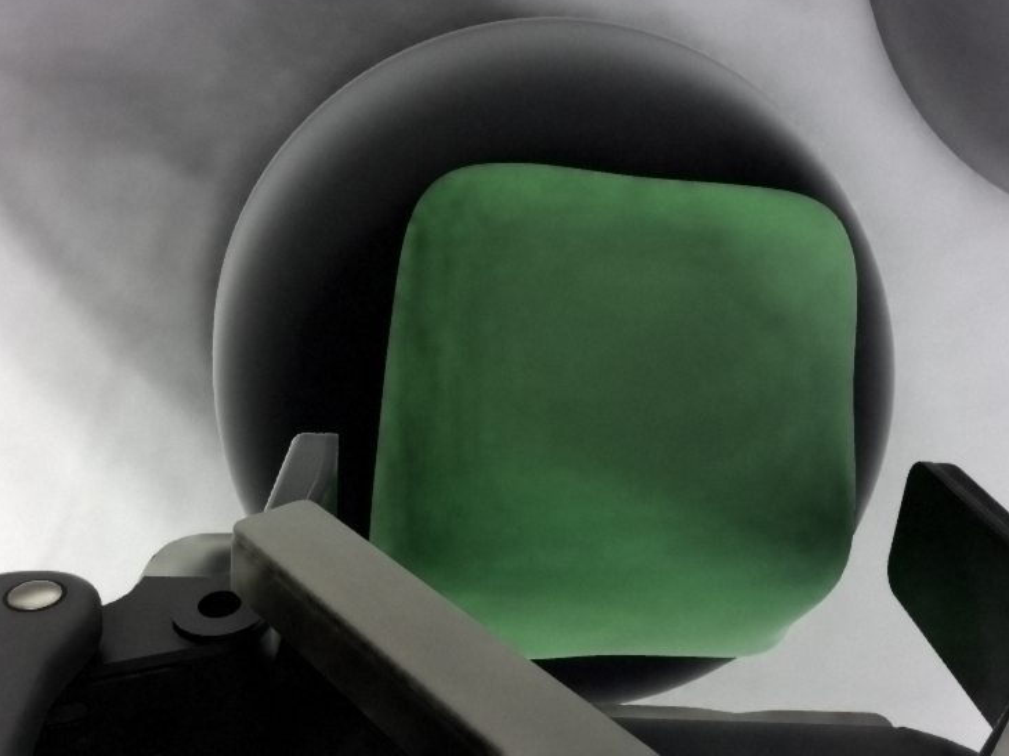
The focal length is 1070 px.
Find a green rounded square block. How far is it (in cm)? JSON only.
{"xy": [588, 371], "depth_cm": 16.7}
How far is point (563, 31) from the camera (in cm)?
23.6
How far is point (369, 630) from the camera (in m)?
0.09
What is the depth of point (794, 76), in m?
0.26
